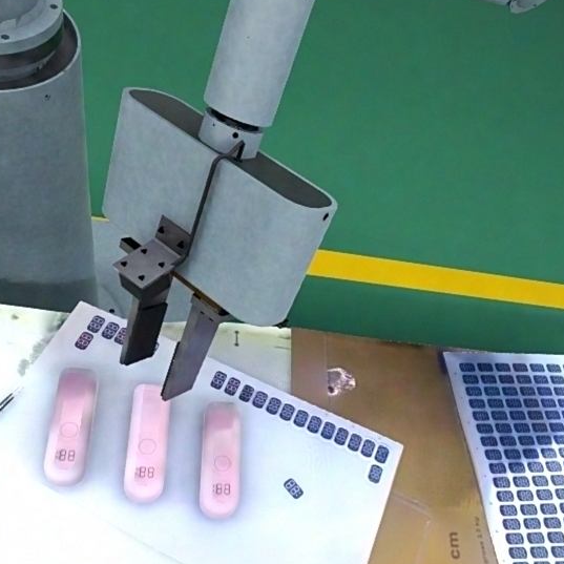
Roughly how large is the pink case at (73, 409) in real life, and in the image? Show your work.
Real span: about 9.7 cm
Opposite edges: (62, 487), (79, 367)
Span in pixels = sqrt((79 - 62)^2 + (487 - 367)^2) = 121 px
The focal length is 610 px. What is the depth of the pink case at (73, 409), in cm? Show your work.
Depth = focal length * real span / span in pixels = 610 * 9.7 / 121 = 48.9 cm
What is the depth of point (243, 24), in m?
0.317
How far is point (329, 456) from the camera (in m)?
0.540
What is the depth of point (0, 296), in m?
0.741
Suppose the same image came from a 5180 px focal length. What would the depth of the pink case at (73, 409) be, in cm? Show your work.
Depth = focal length * real span / span in pixels = 5180 * 9.7 / 121 = 415.3 cm
